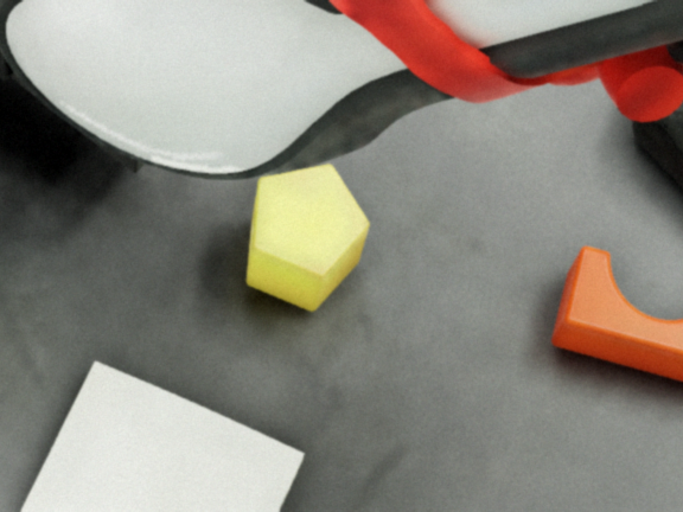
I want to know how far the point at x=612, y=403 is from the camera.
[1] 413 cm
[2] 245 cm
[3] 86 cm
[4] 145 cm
3
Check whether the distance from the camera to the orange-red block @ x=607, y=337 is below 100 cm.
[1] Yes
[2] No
1
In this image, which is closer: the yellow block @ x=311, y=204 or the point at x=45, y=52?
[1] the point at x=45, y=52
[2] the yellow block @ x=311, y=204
1
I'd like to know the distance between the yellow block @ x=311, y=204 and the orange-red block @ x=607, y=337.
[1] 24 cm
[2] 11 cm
2
